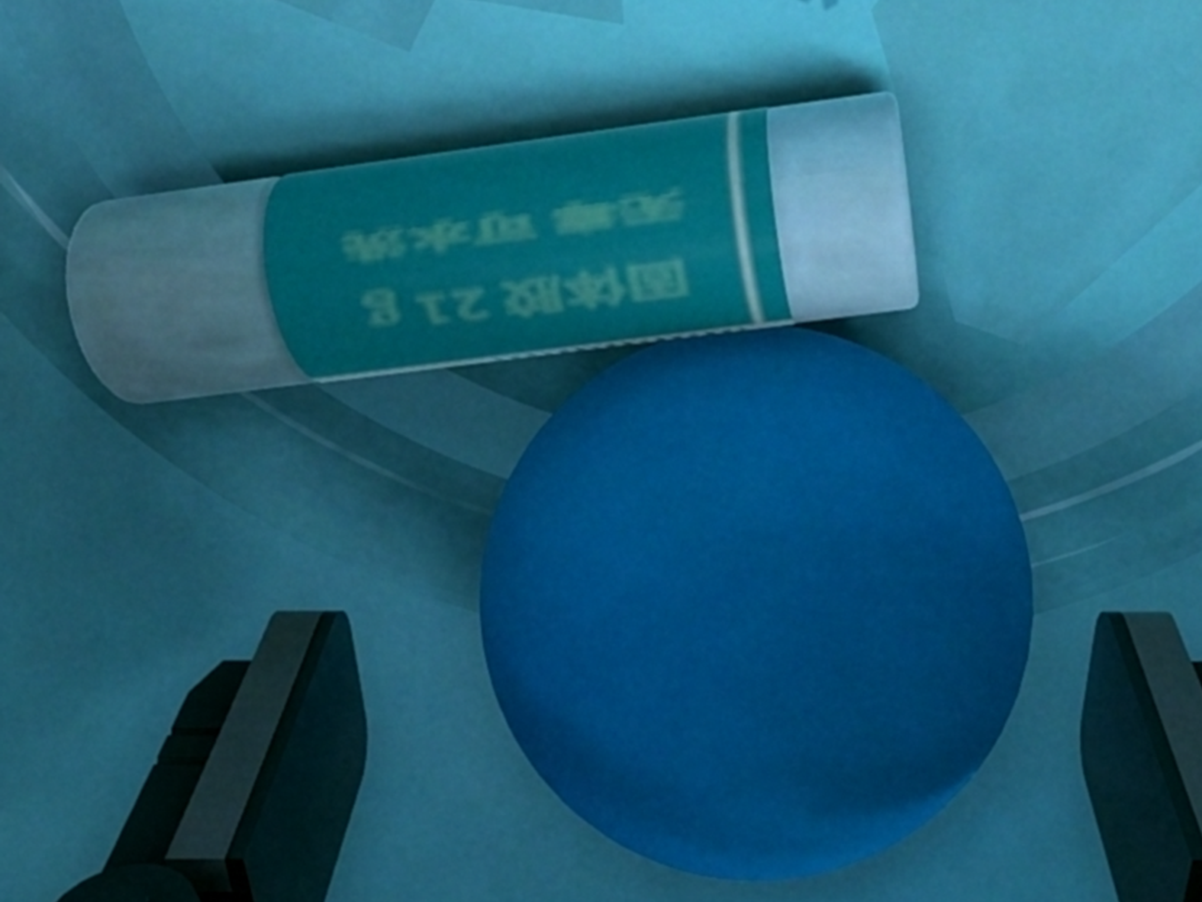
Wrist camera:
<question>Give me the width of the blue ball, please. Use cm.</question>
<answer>About 5.8 cm.</answer>
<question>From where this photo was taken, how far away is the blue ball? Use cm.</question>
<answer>About 14.4 cm.</answer>
